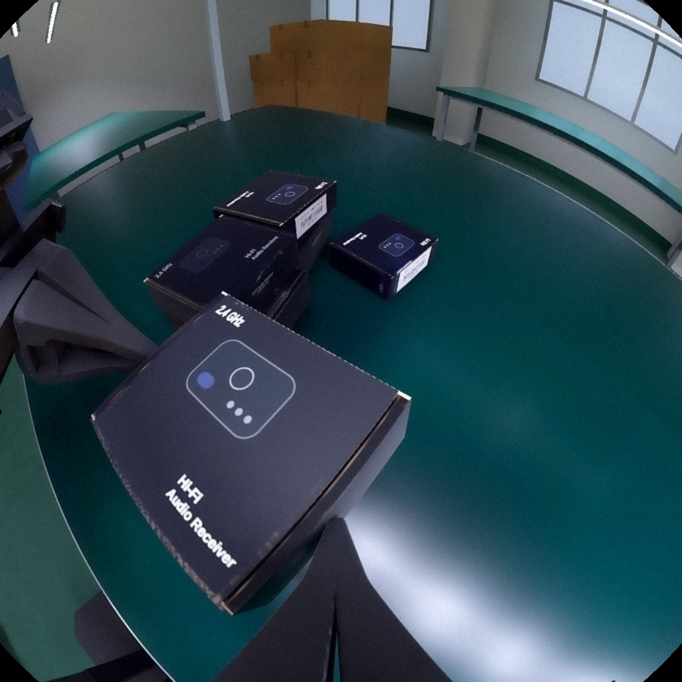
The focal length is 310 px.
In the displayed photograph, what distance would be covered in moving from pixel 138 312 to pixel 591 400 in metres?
0.568

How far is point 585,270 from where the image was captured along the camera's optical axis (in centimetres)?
41.6

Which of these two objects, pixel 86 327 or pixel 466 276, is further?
pixel 466 276

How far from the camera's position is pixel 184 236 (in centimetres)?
44.3

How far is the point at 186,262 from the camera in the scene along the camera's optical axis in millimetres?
240

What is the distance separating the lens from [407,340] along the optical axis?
32.6 cm

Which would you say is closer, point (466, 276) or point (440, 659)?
point (440, 659)

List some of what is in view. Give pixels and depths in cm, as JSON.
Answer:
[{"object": "shut dark box", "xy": [401, 247], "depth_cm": 36.3}]

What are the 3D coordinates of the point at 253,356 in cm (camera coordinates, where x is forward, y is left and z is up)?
(12.1, 3.5, -0.6)

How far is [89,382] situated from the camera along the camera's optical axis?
11.30 inches

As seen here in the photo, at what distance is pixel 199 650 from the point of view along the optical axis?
145 millimetres

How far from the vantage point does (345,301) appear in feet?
1.175

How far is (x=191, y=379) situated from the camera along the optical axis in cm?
11.7

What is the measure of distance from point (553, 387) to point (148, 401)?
0.364 metres

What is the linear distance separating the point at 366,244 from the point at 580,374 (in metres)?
0.308

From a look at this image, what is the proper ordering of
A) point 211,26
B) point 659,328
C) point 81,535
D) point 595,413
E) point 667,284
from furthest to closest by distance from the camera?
point 211,26 → point 667,284 → point 659,328 → point 595,413 → point 81,535

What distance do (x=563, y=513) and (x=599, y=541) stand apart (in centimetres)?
6.1

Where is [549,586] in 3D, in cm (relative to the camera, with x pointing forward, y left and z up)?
(17.2, -18.3, -21.6)
